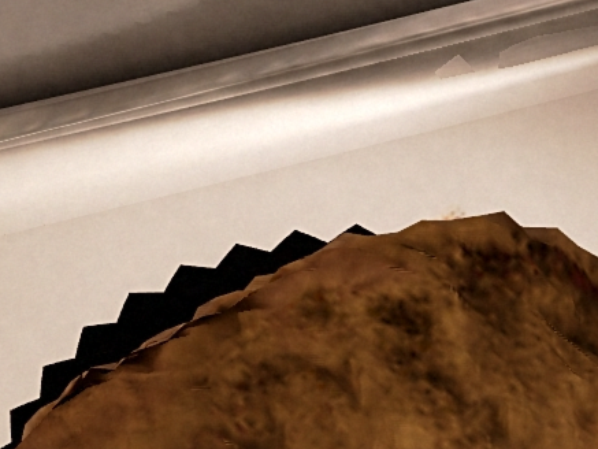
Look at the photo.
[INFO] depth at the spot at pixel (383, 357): 9 cm
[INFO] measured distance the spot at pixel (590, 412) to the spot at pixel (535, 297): 1 cm
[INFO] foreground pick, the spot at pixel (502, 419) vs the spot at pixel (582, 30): the spot at pixel (502, 419)
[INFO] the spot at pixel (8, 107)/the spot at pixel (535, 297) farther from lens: the spot at pixel (8, 107)
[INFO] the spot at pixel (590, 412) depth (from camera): 8 cm
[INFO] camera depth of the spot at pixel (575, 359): 9 cm
